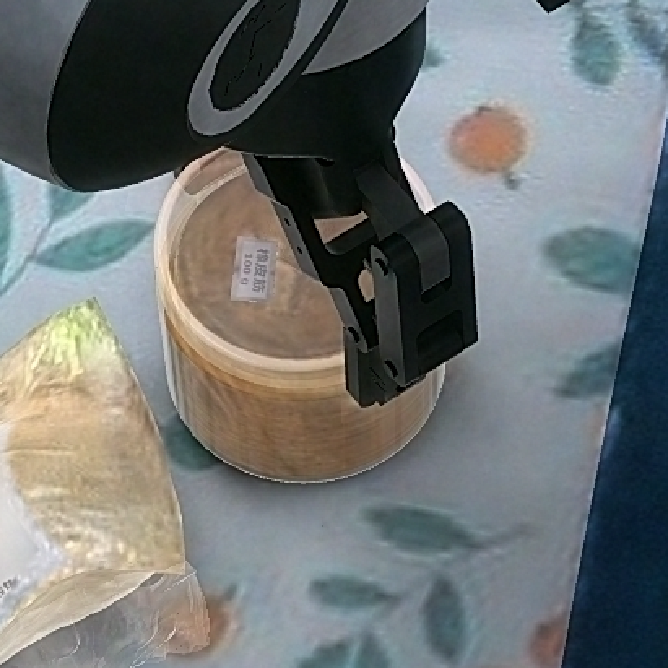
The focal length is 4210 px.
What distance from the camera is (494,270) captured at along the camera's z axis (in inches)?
49.90

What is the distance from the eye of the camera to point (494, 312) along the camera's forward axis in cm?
126.0

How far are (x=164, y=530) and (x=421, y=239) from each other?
0.12m

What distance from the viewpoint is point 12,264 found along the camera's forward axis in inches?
50.13

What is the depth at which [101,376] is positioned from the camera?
118.2cm

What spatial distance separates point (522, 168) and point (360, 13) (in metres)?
0.26

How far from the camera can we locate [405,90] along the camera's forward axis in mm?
1091

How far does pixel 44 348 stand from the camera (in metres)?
1.20

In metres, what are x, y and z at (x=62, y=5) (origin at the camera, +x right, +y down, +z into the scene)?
(-0.058, -0.070, 0.894)

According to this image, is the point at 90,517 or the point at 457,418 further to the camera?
the point at 457,418

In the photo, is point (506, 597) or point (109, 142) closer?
point (109, 142)

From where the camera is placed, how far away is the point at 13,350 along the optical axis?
3.954 ft

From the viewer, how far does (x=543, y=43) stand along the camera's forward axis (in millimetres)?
1307

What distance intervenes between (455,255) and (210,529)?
16.3 centimetres

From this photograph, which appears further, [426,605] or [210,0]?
[426,605]

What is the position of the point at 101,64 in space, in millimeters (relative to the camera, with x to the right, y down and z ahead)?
(-50, -58, 899)

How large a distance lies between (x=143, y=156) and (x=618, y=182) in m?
0.38

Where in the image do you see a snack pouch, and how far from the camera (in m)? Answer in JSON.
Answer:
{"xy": [73, 473], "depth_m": 1.157}
